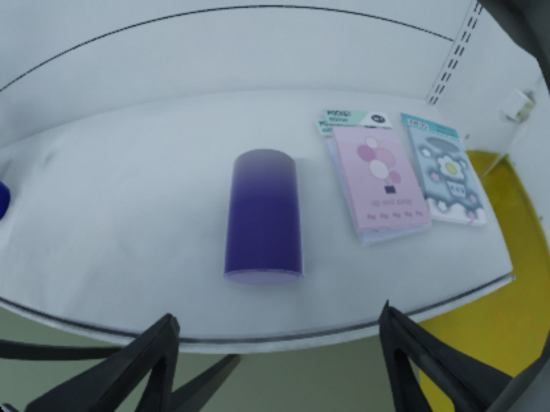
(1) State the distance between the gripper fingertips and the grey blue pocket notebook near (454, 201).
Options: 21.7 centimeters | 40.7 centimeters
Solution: 21.7 centimeters
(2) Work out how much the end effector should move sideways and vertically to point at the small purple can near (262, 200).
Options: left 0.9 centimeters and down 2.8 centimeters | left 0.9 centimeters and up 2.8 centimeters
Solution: left 0.9 centimeters and up 2.8 centimeters
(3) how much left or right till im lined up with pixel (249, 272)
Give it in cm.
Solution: Left 1.6 centimeters.
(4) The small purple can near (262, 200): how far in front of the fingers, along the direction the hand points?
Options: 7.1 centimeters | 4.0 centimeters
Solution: 7.1 centimeters
